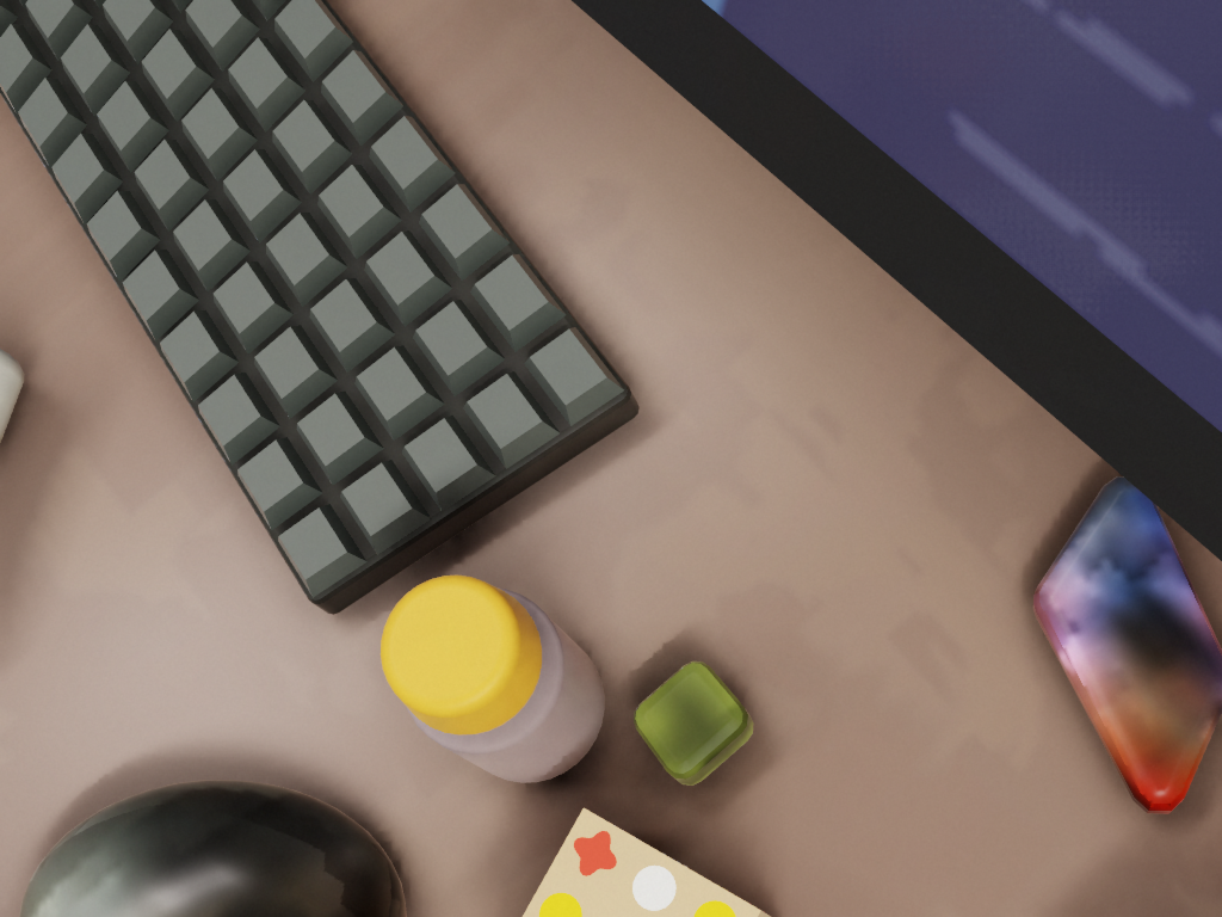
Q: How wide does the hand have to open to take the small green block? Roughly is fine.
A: 2 cm
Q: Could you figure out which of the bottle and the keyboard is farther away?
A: the keyboard
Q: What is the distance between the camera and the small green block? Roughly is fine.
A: 43 cm
